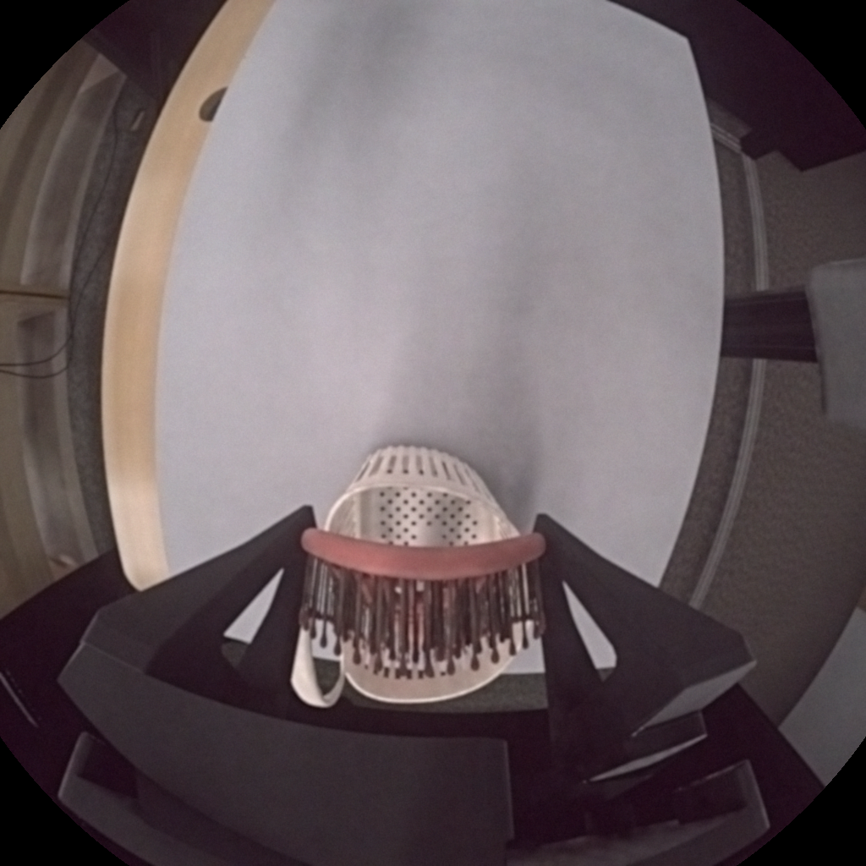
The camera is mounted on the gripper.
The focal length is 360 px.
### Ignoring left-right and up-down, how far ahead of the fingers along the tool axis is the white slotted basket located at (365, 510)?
123 millimeters.

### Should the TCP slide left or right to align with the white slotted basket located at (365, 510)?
Left.

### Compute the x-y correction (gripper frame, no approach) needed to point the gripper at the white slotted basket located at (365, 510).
Left: 50 millimeters, then down: 102 millimeters.

